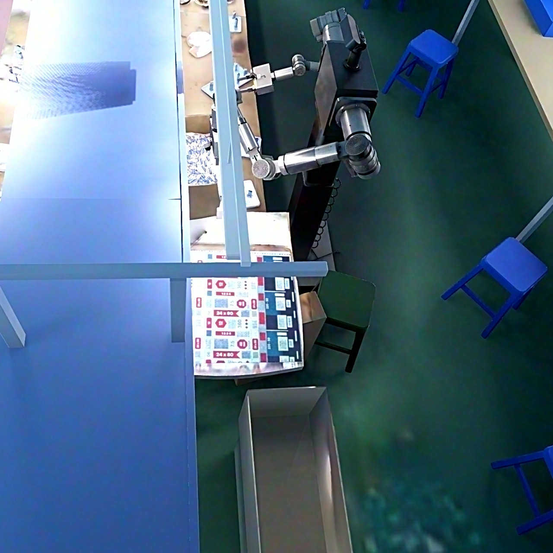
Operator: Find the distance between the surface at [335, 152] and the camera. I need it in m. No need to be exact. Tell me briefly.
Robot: Roughly 2.1 meters from the viewpoint.
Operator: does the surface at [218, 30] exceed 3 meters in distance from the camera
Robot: No
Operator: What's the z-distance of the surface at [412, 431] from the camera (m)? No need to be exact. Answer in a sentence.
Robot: The surface at [412, 431] sits about 3.0 meters away.
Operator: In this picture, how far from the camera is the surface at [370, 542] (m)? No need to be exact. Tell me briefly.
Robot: Looks like 2.7 meters.
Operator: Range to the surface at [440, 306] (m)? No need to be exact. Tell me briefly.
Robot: Roughly 3.4 meters from the viewpoint.
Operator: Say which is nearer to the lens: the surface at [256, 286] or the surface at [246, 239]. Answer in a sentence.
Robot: The nearer one is the surface at [246, 239].
